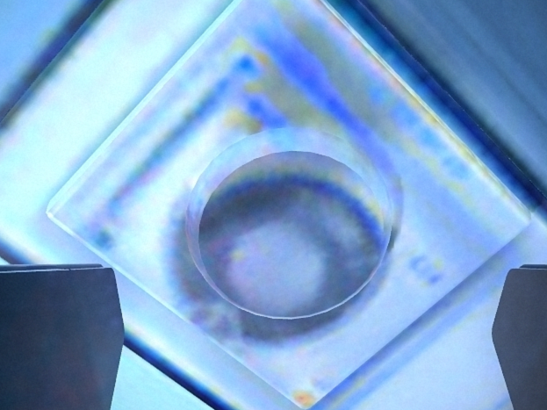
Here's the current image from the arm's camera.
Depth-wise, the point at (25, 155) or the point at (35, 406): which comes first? the point at (35, 406)
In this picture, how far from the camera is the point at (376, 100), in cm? 10.1cm
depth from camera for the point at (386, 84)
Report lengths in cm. 10.0cm
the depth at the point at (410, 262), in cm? 11.1cm
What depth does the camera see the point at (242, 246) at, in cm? 10.4cm
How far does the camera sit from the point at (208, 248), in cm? 10.4cm
